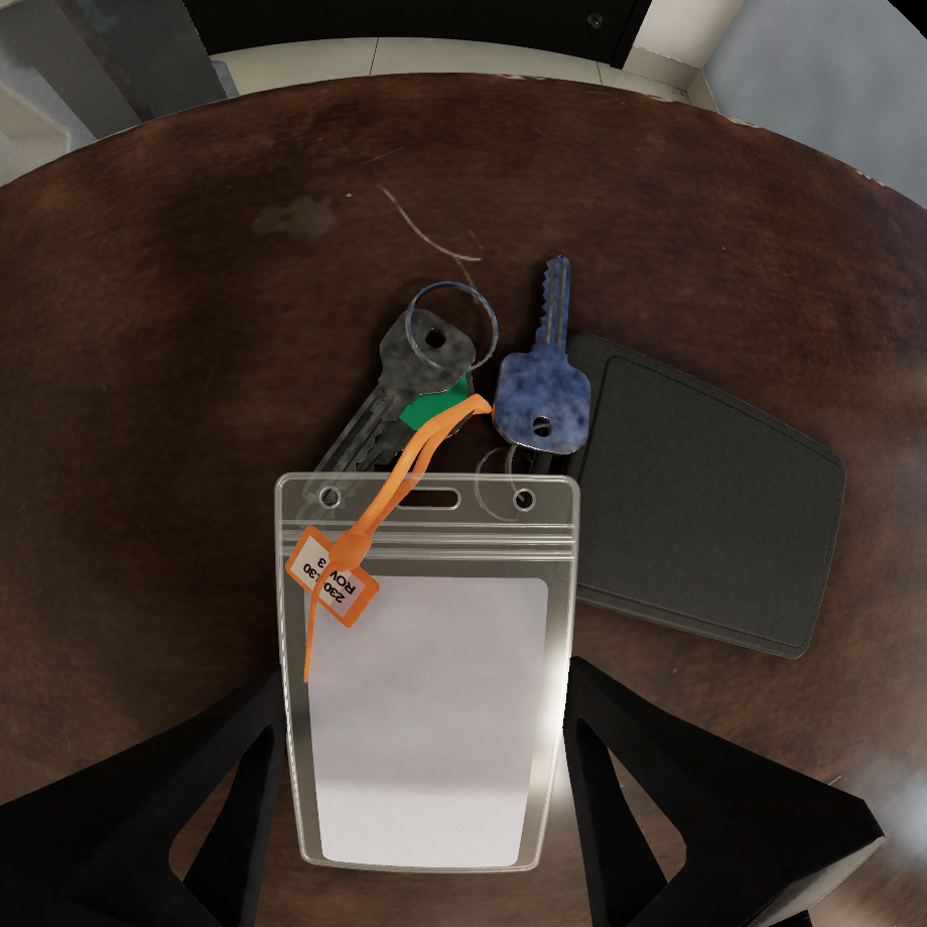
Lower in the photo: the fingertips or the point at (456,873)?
the point at (456,873)

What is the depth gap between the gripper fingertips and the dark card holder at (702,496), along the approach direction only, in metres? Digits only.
0.019

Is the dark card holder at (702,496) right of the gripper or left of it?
right

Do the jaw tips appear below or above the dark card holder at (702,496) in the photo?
below

